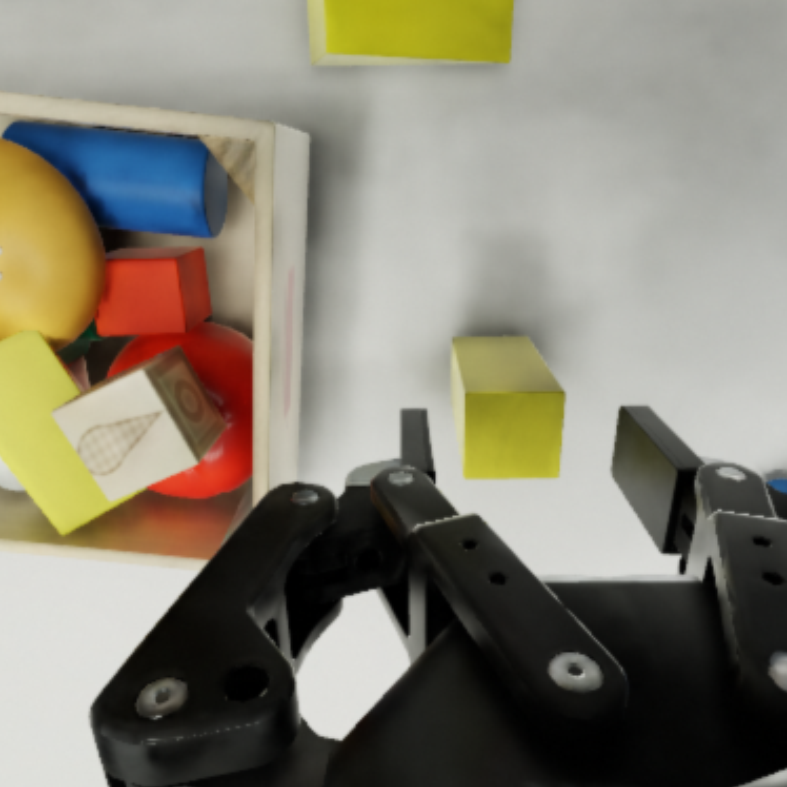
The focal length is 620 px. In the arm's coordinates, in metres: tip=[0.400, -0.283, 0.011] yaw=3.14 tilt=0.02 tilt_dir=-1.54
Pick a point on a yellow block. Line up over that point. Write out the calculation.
Yellow block: pixel (506, 379)
Where the gripper would land: (512, 424)
Offset right in the picture ≈ -0.001 m
Offset up in the picture ≈ 0.010 m
Picture right, in the arm's axes = (cos(yaw), sin(yaw)) = (cos(3.14), sin(3.14)) = (-1.000, 0.002)
Picture up, in the arm's axes = (-sin(yaw), cos(yaw)) = (-0.002, -1.000)
Move = offset right · picture right + offset up · picture up = -0.001 · (-1.000, 0.002) + 0.010 · (-0.002, -1.000) = (0.001, -0.010) m
Target = tip + move = (0.400, -0.283) + (0.001, -0.010) = (0.401, -0.293) m
Distance to move = √(0.001² + (-0.010)²) = 0.010 m
Already lined up (within 0.02 m)? 0.010 < 0.02, so yes
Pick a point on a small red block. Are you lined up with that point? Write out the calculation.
Small red block: pixel (156, 276)
Where the gripper would land: (512, 424)
Offset right in the picture ≈ -0.108 m
Offset up in the picture ≈ 0.039 m
Picture right, in the arm's axes = (cos(yaw), sin(yaw)) = (cos(3.14), sin(3.14)) = (-1.000, 0.002)
Picture up, in the arm's axes = (-sin(yaw), cos(yaw)) = (-0.002, -1.000)
Move = offset right · picture right + offset up · picture up = -0.108 · (-1.000, 0.002) + 0.039 · (-0.002, -1.000) = (0.108, -0.039) m
Target = tip + move = (0.400, -0.283) + (0.108, -0.039) = (0.508, -0.322) m
Distance to move = √(0.108² + (-0.039)²) = 0.115 m
Lined up (within 0.02 m)? 0.115 ≥ 0.02, so no
